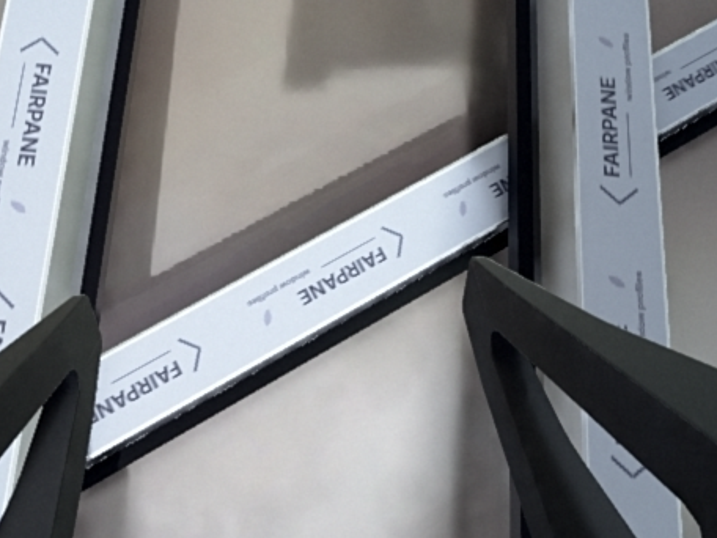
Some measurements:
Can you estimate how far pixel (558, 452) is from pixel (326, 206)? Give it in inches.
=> Looks like 7 inches.
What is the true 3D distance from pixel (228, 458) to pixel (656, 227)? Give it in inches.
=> About 8 inches, straight-line.
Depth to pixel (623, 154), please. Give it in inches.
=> About 9 inches.
